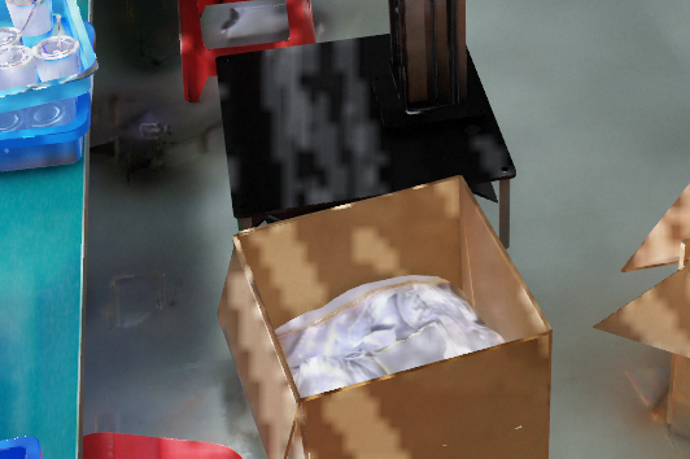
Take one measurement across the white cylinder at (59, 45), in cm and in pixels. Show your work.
Physical size ≈ 5.9 cm
Opposite edges: (32, 52), (78, 41)
Size in the image = √((78 − 32)² + (52 − 41)²) = 47 px
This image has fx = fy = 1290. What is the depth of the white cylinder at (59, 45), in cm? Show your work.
Depth = focal length × physical size ÷ size in the image = 1290 × 5.9 ÷ 47 = 161.9 cm
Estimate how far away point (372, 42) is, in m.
2.62
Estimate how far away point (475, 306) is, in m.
2.33
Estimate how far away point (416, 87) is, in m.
2.34
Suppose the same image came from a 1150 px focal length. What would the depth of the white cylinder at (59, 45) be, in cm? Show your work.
Depth = focal length × physical size ÷ size in the image = 1150 × 5.9 ÷ 47 = 144.4 cm
